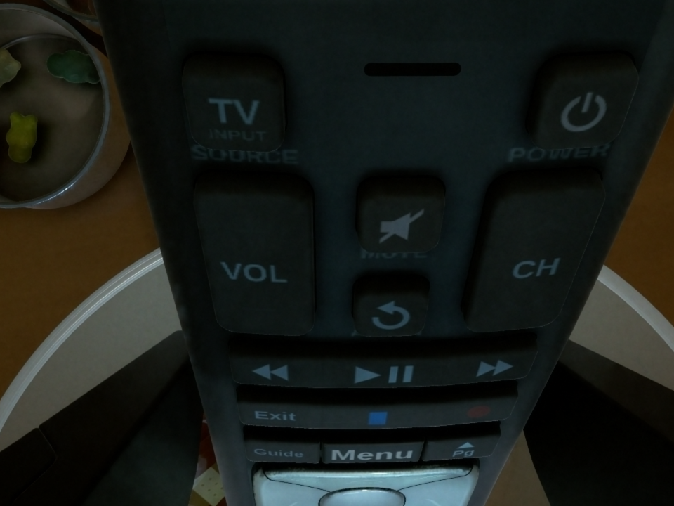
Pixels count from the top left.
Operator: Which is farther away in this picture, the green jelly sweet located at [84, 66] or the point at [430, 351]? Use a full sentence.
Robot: Between the green jelly sweet located at [84, 66] and the point at [430, 351], the greater distance from the camera belongs to the green jelly sweet located at [84, 66].
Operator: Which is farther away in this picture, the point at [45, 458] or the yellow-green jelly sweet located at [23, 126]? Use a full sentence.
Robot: Between the point at [45, 458] and the yellow-green jelly sweet located at [23, 126], the greater distance from the camera belongs to the yellow-green jelly sweet located at [23, 126].
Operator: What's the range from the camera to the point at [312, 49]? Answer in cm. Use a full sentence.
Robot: The point at [312, 49] sits 5.1 centimeters from the camera.
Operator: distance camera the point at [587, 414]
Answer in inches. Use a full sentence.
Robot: Relative to the camera, the point at [587, 414] sits at a depth of 3.4 inches.
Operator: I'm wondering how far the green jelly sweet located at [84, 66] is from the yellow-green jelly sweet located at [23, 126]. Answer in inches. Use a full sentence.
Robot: A straight line from the yellow-green jelly sweet located at [23, 126] to the green jelly sweet located at [84, 66] would be 1.1 inches long.
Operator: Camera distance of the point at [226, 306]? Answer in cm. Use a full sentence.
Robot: The camera is separated from the point at [226, 306] by 6.9 centimeters.
